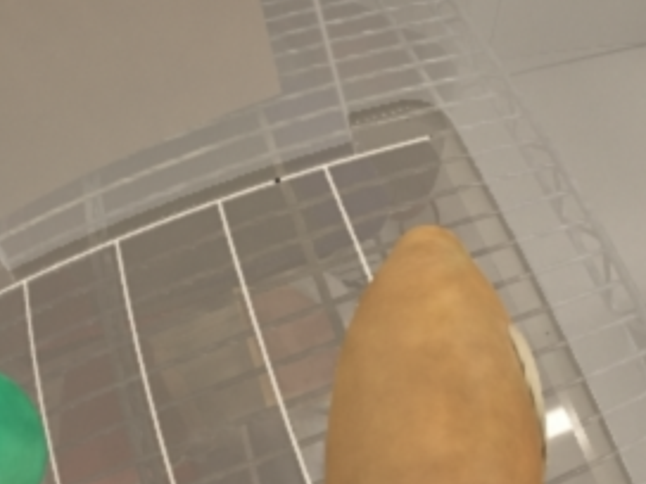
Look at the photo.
Prompt: Tell me the distance from the viewpoint to the loaf at <431, 368>. Report lengths in mm. Don't use digits.
Response: One hundred eleven millimetres

Prompt: How far is the spot at pixel <461, 269> located from the loaf at <431, 368>? Report lengths in mm. Don't use digits.
Response: Thirty millimetres

Prompt: Which one's further back, the green ball at <5, 456> or the spot at pixel <357, 364>?
Response: The green ball at <5, 456>

Prompt: I need the actual distance from the green ball at <5, 456> to the spot at pixel <343, 380>, not the on-screen one. Report lengths in mm. Don't use digits.
Response: One hundred seventy-seven millimetres

Prompt: Given the spot at pixel <378, 423> and the spot at pixel <461, 269>, return the one farther from the camera.
Response: The spot at pixel <461, 269>

Prompt: Does the spot at pixel <17, 392> lie farther from the camera than the spot at pixel <526, 430>?
Response: Yes

Prompt: distance from the spot at pixel <378, 423> to the spot at pixel <357, 364>? Report lengths in mm. Don't use digits.
Response: Sixteen millimetres

Prompt: The spot at pixel <526, 430> is how far from the spot at pixel <17, 392>? Report lengths in mm. Don't use digits.
Response: Two hundred twenty-six millimetres

